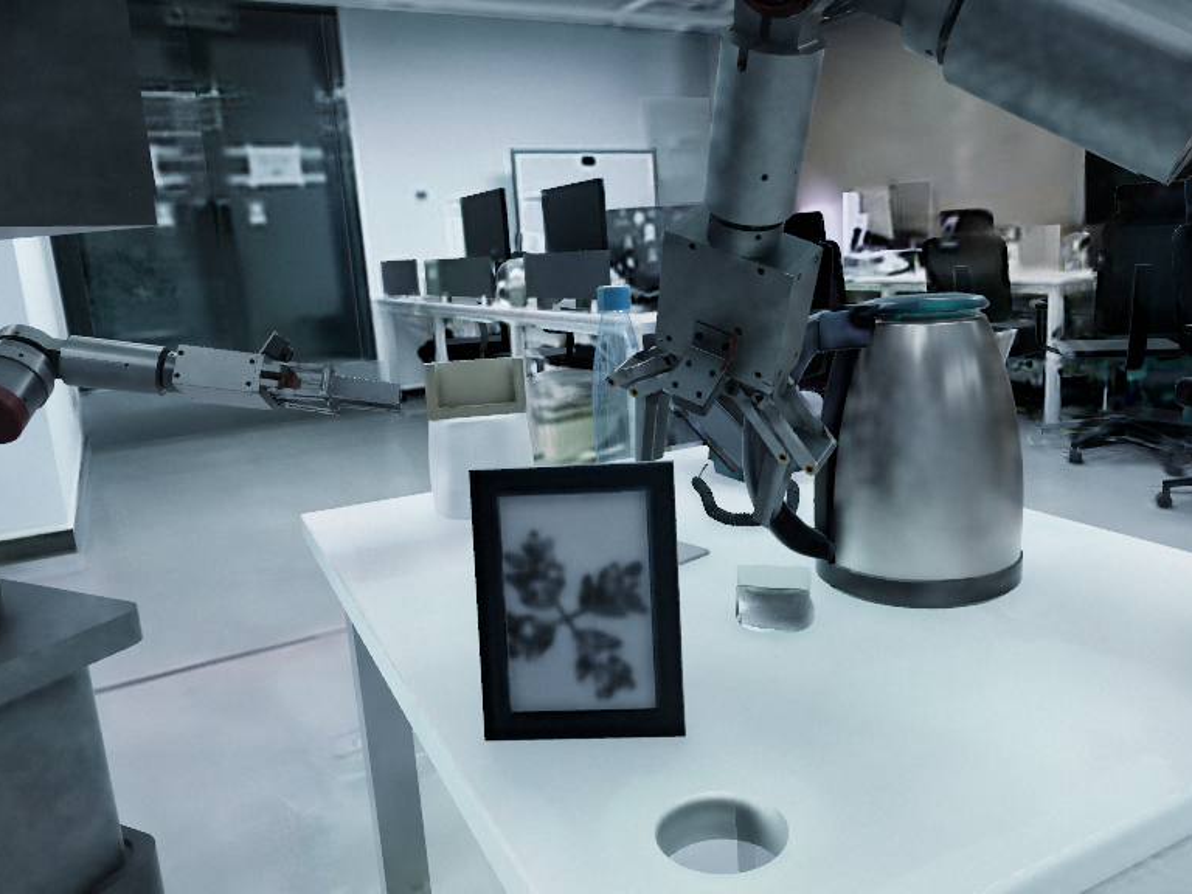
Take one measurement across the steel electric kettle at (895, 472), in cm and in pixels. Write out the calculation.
Real size ≈ 22.1 cm
Edge pixels: (895, 296), (895, 606)
Size in the image = 606 − 296 = 310 px
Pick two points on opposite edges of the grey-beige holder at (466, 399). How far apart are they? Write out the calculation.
Real size ≈ 10.2 cm
Edge pixels: (425, 392), (524, 384)
Size in the image = √((524 − 425)² + (392 − 384)²) = 99 px
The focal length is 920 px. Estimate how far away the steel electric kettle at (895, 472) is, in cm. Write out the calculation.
Distance from the camera = focal length × real size / size in the image = 920 × 22.1 / 310 = 65.6 cm
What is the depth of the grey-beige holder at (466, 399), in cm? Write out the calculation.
Distance from the camera = focal length × real size / size in the image = 920 × 10.2 / 99 = 94.8 cm
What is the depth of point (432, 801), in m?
1.81
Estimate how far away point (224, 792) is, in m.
1.88
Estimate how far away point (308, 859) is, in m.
1.65
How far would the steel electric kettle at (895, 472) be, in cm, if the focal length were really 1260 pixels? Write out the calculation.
Distance from the camera = focal length × real size / size in the image = 1260 × 22.1 / 310 = 89.8 cm
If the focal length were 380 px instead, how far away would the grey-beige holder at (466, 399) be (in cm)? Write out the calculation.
Distance from the camera = focal length × real size / size in the image = 380 × 10.2 / 99 = 39.2 cm
